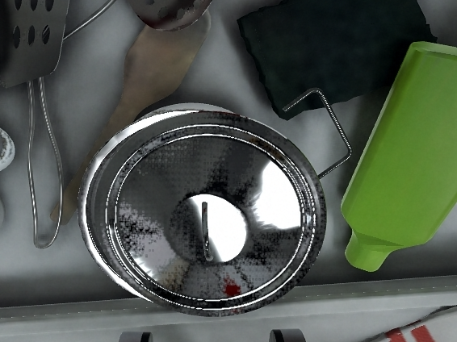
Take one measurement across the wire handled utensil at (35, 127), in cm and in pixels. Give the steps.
True span: about 12.1 cm
Opposite edges: (35, 9), (35, 245)
Apparent span = 245 - 9 = 236 px
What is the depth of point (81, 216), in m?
0.150
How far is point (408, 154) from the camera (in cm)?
14.6
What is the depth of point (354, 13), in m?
0.136
